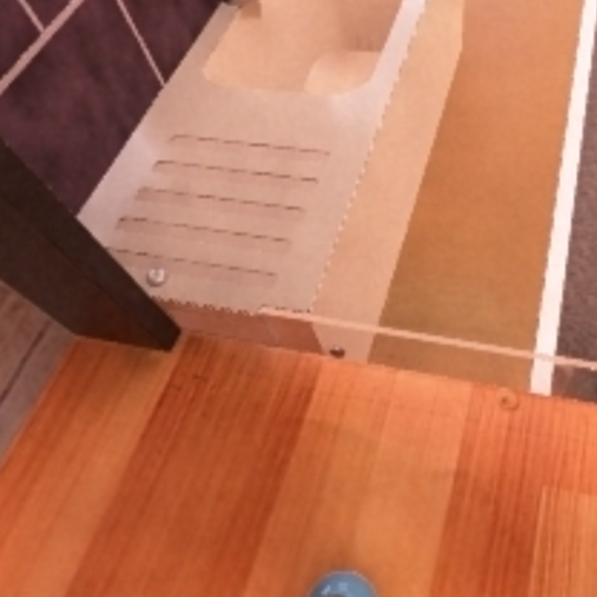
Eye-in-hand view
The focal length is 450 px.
1. The point at column 348, row 208 or the point at column 182, row 84, which one's closer?
point at column 348, row 208
2. From the point at column 182, row 84, how far is the point at column 18, row 50 (mm)? Leave out the unit.
81
3. Work out how far the point at column 595, row 291 is from the camera's viewpoint. Measure in mm. Leave out the unit.
688
